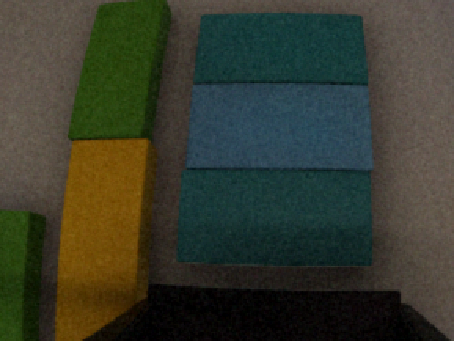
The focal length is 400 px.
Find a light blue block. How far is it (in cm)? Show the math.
Pixel: (220, 135)
Edge pixels: (188, 125), (370, 128)
Span in the image = sqrt((370 - 188)^2 + (128 - 125)^2) = 182 px
Real span ≈ 6.2 cm
Distance = focal length * real span / span in the image = 400 * 6.2 / 182 = 13.6 cm
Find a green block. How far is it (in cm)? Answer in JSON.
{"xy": [7, 293], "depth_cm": 12.4}
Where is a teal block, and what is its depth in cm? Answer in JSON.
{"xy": [300, 41], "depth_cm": 13.9}
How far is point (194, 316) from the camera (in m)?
0.093
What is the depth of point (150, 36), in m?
0.143
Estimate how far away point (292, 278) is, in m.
0.135
